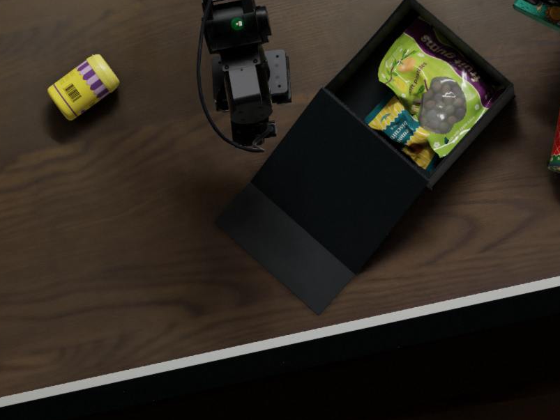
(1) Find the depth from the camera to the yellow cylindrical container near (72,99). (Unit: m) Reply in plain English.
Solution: It's about 4.53 metres away.
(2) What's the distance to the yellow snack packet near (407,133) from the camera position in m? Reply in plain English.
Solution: I'd estimate 4.50 metres.
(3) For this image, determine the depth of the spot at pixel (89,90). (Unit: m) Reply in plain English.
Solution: 4.53 metres.
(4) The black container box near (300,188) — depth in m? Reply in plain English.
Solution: Looks like 4.51 metres.
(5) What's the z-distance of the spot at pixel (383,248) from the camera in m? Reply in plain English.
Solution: The camera is 4.51 metres from the spot at pixel (383,248).
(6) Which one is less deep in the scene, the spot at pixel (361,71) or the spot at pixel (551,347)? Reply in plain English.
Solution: The spot at pixel (551,347) sits closer.
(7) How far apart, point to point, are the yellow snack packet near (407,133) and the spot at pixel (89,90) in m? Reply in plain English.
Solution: It's about 0.45 metres.
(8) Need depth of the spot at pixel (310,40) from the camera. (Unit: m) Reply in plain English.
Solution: About 4.56 metres.
